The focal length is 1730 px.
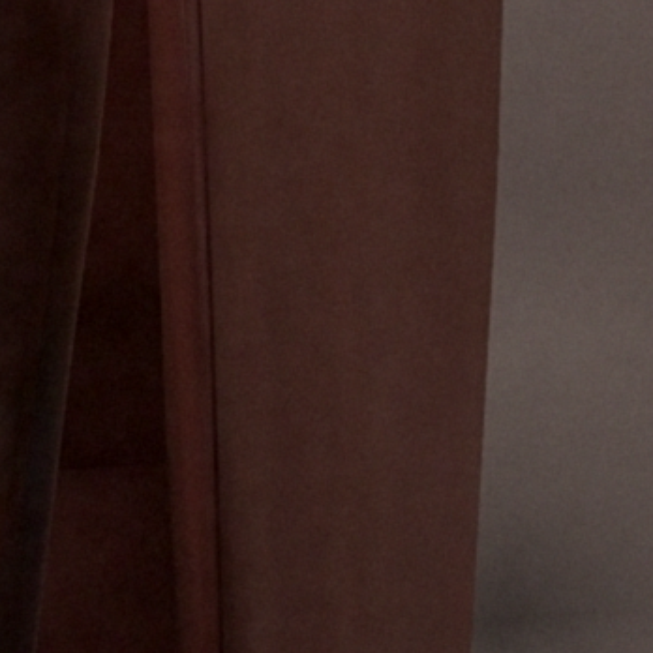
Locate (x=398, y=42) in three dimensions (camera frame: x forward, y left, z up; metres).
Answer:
(0.027, -0.001, 0.004)

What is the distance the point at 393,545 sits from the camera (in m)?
0.031

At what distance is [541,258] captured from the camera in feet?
0.070

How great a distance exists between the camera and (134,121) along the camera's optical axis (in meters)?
0.216

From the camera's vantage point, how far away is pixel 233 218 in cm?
6.1

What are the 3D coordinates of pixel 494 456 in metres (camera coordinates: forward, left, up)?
(0.023, -0.002, -0.002)

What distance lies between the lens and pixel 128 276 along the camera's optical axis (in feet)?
0.739

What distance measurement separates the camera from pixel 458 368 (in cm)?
2.4

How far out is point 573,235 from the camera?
0.021m

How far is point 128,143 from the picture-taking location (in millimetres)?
217

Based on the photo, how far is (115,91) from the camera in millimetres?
214

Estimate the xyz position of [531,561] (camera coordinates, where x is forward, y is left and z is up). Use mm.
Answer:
(24, -3, -3)

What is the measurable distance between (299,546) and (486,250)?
0.025 metres
